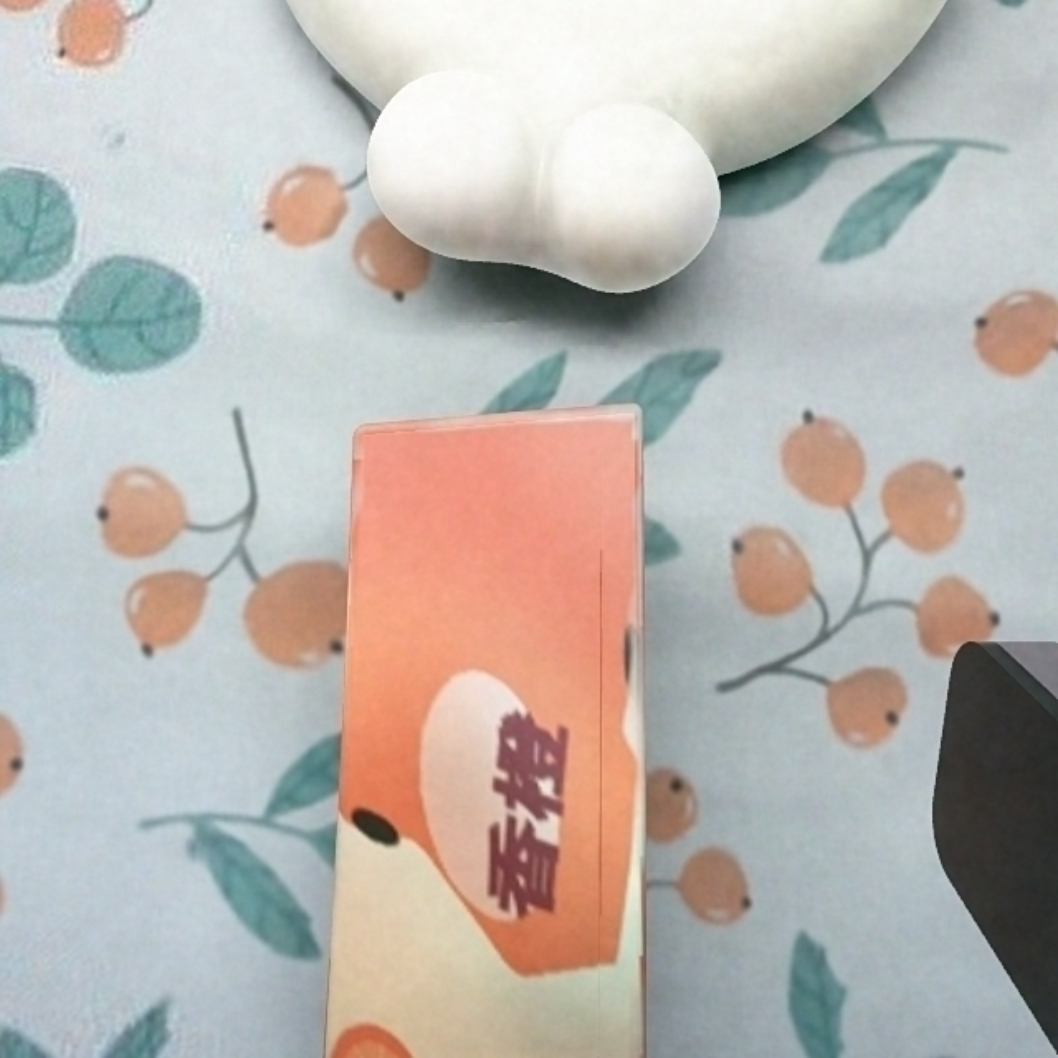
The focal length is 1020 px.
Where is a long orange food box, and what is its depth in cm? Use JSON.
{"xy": [490, 878], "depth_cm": 15.7}
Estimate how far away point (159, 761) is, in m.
0.242
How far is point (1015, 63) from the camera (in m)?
0.269
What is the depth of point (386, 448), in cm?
16.7
